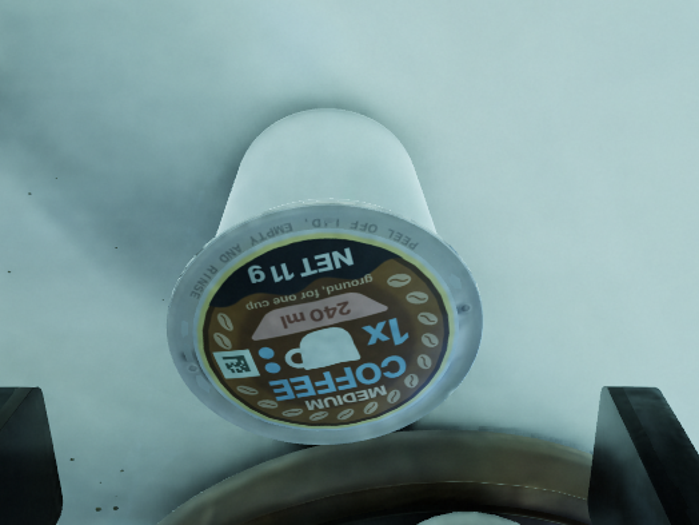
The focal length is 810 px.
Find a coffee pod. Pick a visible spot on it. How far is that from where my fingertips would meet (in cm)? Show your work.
Where the fingertips would meet: pixel (326, 408), depth ≈ 12.0 cm
Coffee pod: pixel (312, 313), depth ≈ 12.3 cm
Forward = object depth - fingertip depth = 12.3 - 12.0 = 0.3 cm
Right of the fingertips ≈ -0.2 cm
Down from the fingertips ≈ -1.4 cm
Straight-line distance = √(forward² + right² + down²) = √(0.3² + (-0.2)² + (-1.4)²) = 1.4 cm
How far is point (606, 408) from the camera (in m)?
0.106
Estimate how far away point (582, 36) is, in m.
0.151
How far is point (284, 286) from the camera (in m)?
0.121
